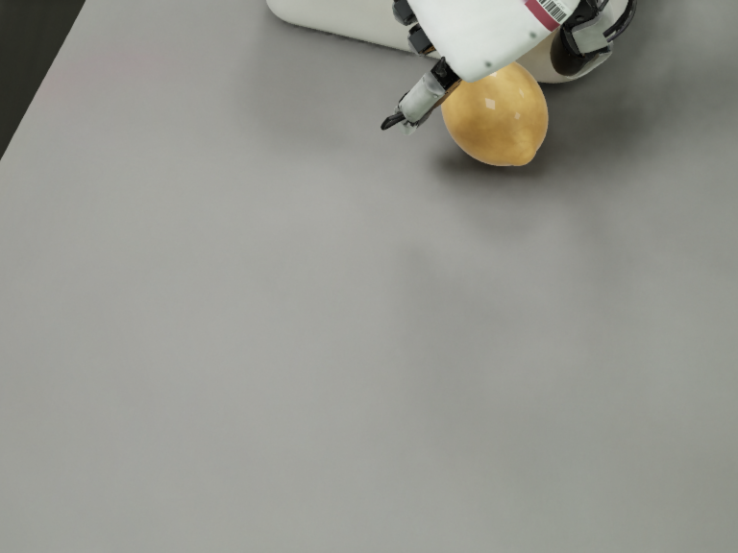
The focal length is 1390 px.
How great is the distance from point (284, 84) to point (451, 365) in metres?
0.271

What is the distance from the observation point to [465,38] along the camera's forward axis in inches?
30.58

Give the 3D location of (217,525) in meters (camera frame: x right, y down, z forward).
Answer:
(-0.087, 0.144, 0.807)

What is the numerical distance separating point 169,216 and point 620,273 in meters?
0.304

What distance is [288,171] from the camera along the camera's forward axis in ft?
3.140

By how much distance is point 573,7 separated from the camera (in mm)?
772

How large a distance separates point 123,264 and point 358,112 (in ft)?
0.646

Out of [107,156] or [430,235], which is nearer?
[430,235]

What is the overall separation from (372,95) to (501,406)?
10.69 inches

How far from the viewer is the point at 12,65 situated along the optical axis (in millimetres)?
1378

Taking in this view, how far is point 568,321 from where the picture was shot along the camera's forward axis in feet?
2.822

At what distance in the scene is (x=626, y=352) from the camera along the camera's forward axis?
33.15 inches

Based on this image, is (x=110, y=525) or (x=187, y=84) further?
(x=187, y=84)

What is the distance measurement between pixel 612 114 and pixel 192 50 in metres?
0.315

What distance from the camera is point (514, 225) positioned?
0.908 meters

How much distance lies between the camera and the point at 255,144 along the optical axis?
3.199 feet

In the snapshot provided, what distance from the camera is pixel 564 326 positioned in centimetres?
85.8

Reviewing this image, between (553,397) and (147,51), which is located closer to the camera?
(553,397)

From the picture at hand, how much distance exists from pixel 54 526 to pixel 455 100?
1.200ft

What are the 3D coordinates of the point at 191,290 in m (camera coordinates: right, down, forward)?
(-0.115, 0.009, 0.907)

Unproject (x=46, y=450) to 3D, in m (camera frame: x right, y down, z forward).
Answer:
(-0.196, 0.106, 0.849)

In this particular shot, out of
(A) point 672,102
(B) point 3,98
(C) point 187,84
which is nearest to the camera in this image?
(A) point 672,102

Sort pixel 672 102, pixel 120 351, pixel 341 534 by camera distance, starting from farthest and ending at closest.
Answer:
pixel 672 102
pixel 120 351
pixel 341 534
